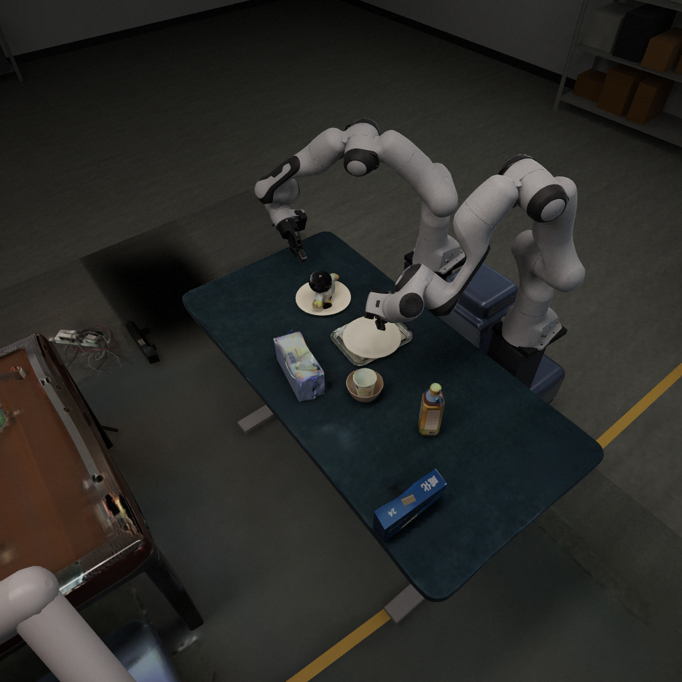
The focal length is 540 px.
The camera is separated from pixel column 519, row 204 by 1.4 m.
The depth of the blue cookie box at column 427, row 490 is 1.4 m.
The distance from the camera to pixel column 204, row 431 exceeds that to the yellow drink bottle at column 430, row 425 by 0.9 m.
